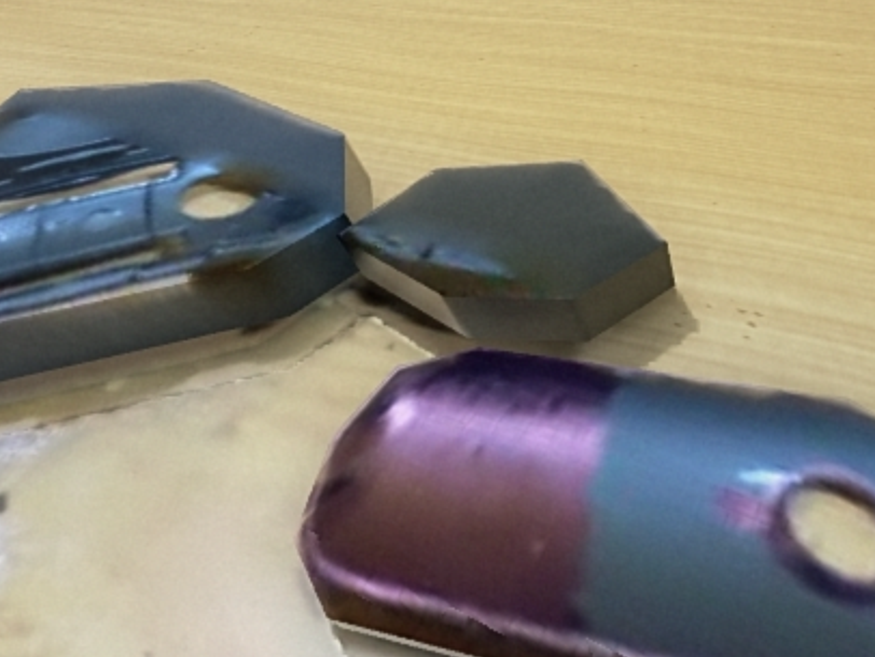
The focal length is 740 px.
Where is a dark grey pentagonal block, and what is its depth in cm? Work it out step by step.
Pixel: (498, 235)
Edges: (356, 263), (668, 246)
Apparent span = sqrt((668 - 356)^2 + (263 - 246)^2) = 312 px
True span ≈ 4.5 cm
Distance from the camera = focal length * true span / apparent span = 740 * 4.5 / 312 = 10.7 cm
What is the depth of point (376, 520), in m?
0.072
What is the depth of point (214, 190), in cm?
10.8
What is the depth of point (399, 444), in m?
0.079
